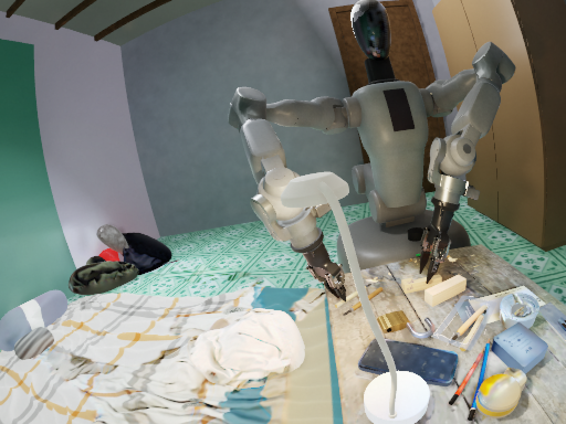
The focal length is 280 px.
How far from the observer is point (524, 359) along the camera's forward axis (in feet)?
0.938

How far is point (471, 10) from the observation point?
1048 millimetres

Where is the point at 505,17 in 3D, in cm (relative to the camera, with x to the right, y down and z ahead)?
(105.1, -92.1, 80.3)

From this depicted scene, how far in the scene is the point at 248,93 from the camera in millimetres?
706

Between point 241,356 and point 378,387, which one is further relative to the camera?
point 241,356

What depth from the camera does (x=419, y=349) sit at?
427mm

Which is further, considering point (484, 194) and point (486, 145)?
point (484, 194)

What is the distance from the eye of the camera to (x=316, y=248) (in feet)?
1.836

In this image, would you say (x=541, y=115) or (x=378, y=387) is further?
(x=541, y=115)

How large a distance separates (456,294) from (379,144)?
1.758ft

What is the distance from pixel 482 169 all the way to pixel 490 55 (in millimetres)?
1252

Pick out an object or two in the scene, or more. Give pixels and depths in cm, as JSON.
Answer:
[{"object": "clear plastic packaging", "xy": [464, 306], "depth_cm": 49.2}, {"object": "round ashtray", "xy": [521, 309], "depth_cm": 39.9}, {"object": "beige yellow disc", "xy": [494, 396], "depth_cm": 25.5}, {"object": "blue-grey box", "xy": [512, 343], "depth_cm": 32.8}]

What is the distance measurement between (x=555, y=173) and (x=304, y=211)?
129.2 cm

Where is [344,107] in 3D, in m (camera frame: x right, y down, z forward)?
(0.214, -0.364, 0.922)

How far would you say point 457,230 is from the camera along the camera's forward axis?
3.034 ft

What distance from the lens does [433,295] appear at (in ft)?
1.771

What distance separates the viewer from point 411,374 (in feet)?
1.182

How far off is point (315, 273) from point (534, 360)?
0.488 metres
